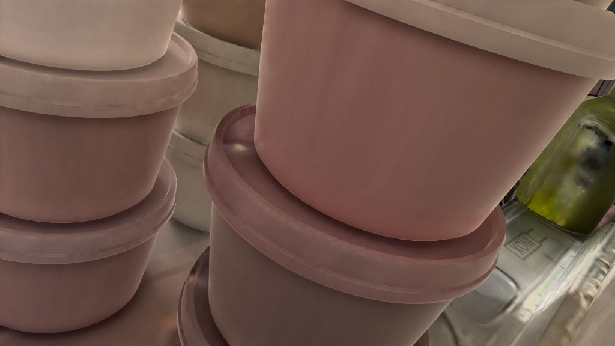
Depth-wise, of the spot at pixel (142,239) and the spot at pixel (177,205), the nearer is the spot at pixel (142,239).
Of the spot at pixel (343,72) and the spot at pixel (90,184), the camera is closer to the spot at pixel (343,72).
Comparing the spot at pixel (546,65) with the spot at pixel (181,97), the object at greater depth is the spot at pixel (181,97).
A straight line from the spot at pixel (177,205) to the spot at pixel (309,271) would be 9.3 inches long.
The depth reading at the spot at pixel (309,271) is 5.3 inches.
